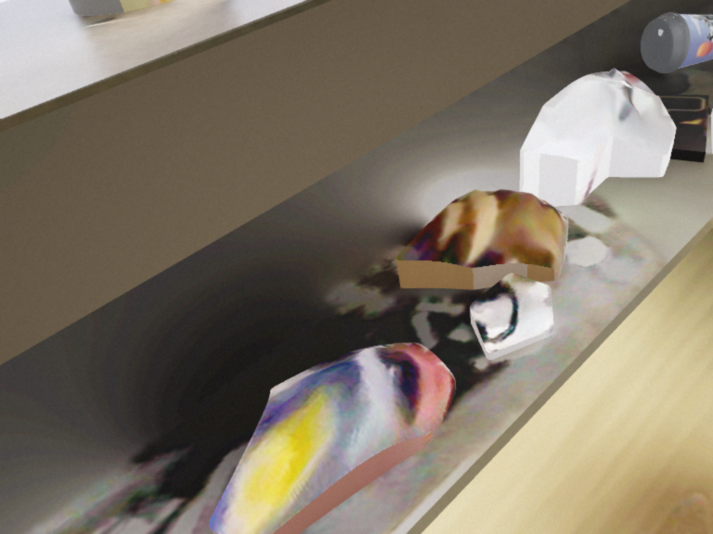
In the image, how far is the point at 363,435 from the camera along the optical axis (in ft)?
1.473

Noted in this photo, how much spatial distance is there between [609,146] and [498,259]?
0.804 feet

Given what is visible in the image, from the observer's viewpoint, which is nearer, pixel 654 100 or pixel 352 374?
pixel 352 374

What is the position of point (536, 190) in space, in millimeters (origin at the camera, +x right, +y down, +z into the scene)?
(216, -92, 704)

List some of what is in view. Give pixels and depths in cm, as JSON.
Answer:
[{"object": "white block", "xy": [525, 321], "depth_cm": 56.1}]

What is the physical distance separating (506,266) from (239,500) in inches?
13.55

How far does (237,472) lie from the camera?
1.421 ft

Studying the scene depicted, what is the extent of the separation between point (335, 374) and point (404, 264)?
18.7 centimetres

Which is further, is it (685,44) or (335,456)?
(685,44)

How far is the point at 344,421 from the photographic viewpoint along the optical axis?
45.0 cm

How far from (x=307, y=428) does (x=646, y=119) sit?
580 millimetres

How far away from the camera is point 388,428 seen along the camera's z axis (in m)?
0.457

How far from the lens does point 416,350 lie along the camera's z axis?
0.521 metres

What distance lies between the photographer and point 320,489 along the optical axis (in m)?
0.435

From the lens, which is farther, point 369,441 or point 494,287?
point 494,287

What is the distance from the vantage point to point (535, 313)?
563mm

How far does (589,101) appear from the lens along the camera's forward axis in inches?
28.07

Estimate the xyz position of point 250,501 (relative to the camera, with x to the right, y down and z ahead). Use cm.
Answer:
(-7.8, 17.2, 42.9)
